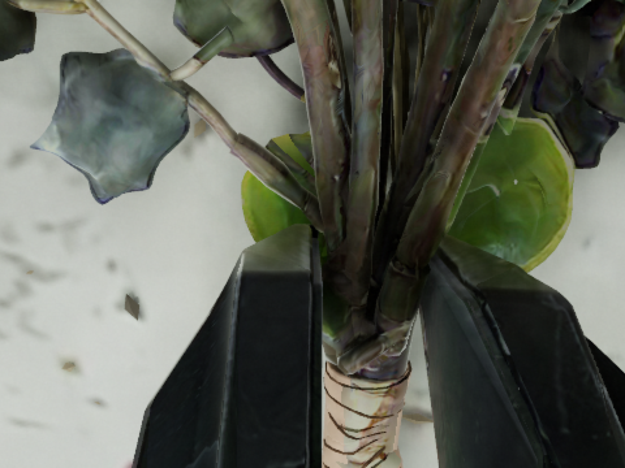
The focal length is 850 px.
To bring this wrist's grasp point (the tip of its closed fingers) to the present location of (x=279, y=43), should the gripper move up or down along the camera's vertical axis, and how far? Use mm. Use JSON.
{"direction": "up", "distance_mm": 22}

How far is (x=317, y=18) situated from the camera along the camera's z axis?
87mm

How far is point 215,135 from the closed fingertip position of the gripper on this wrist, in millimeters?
31

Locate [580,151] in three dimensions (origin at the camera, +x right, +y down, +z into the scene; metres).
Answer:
(0.036, -0.011, 0.116)

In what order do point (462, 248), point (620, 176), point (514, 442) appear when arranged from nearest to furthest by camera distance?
point (514, 442) → point (462, 248) → point (620, 176)

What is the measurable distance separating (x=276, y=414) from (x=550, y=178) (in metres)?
0.065

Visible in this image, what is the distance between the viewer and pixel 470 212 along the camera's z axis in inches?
4.62

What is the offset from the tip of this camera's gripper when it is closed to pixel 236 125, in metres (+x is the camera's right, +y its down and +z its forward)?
(-0.020, -0.017, 0.014)

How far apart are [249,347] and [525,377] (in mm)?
23

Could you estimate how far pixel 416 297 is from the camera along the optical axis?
10.3 cm

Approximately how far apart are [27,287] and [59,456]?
3.3 cm

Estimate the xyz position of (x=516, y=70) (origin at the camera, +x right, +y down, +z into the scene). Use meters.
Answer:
(0.022, -0.018, 0.094)

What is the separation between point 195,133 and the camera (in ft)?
0.418

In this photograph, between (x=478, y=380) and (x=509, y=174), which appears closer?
(x=478, y=380)

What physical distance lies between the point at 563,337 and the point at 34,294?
3.62 inches

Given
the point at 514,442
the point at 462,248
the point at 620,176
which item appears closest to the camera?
the point at 514,442

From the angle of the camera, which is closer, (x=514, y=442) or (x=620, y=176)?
(x=514, y=442)

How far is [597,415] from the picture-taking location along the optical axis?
6.7 cm

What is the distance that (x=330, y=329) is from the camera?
0.109 m

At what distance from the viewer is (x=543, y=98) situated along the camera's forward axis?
0.111 metres

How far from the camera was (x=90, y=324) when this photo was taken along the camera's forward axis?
14.0 centimetres

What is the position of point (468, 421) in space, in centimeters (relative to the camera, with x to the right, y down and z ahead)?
(1.5, 1.9, 8.4)

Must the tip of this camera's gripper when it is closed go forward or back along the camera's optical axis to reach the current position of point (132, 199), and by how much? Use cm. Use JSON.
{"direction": "forward", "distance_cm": 1.9}

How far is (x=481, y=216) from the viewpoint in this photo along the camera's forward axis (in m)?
0.117

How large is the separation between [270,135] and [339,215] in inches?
1.25

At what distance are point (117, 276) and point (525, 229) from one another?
6.4 centimetres

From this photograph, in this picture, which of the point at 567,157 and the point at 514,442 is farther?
the point at 567,157
